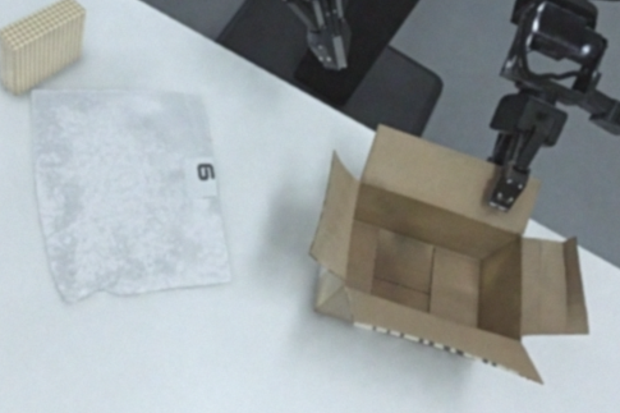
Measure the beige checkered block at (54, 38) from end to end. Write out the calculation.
Real size: about 11.0 cm
Edge pixels: (0, 66), (84, 24)
Size in the image = sqrt((84 - 0)^2 + (66 - 24)^2) = 94 px
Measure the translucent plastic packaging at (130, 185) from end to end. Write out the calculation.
Real size: about 21.6 cm
Edge pixels: (37, 198), (215, 174)
Size in the image = sqrt((215 - 37)^2 + (198 - 174)^2) = 180 px
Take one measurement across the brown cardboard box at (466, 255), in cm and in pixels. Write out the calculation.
Real size: about 31.5 cm
Edge pixels: (322, 210), (584, 293)
Size in the image = sqrt((584 - 322)^2 + (293 - 210)^2) = 275 px
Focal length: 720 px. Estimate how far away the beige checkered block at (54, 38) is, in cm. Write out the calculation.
Distance from the camera = focal length * real size / size in the image = 720 * 11.0 / 94 = 84.3 cm
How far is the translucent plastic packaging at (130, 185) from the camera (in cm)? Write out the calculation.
Distance from the camera = focal length * real size / size in the image = 720 * 21.6 / 180 = 86.4 cm
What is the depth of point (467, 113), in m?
2.188
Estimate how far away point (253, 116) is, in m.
0.971
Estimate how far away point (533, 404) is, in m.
0.888
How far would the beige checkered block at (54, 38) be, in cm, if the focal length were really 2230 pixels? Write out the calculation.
Distance from the camera = focal length * real size / size in the image = 2230 * 11.0 / 94 = 261.0 cm
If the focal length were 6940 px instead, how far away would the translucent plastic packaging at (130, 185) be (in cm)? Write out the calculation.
Distance from the camera = focal length * real size / size in the image = 6940 * 21.6 / 180 = 832.8 cm
